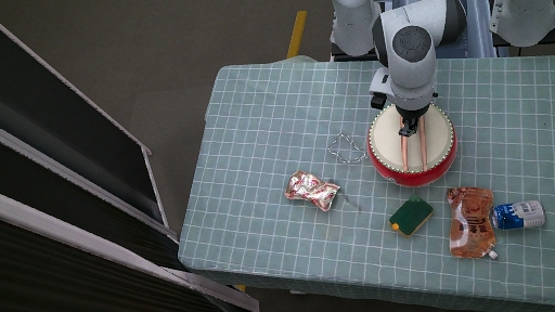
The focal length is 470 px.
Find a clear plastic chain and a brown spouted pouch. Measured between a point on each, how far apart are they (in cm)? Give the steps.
Clear plastic chain: at (335, 153), depth ≈ 142.6 cm
Brown spouted pouch: at (477, 233), depth ≈ 121.7 cm
Gap across the image ≈ 40.1 cm
Depth gap = 142.6 − 121.7 = 20.9 cm
Total distance = √(gap across the image² + depth gap²) = √(40.1² + 20.9²) = 45.2 cm
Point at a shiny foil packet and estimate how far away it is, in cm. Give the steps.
Location: (317, 189)
Opposite edges: (288, 182), (333, 198)
Size in the image = √((333 − 288)² + (198 − 182)²) = 48 px
True size ≈ 14.7 cm
Distance from the camera = focal length × true size / size in the image = 470 × 14.7 / 48 = 143.9 cm
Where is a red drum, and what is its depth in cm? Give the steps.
Location: (381, 141)
Opposite edges: (367, 146), (457, 143)
Size in the image = √((457 − 367)² + (146 − 143)²) = 90 px
True size ≈ 23.2 cm
Distance from the camera = focal length × true size / size in the image = 470 × 23.2 / 90 = 121.2 cm
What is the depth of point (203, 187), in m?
1.50
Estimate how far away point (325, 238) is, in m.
1.33
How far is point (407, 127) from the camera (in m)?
1.06
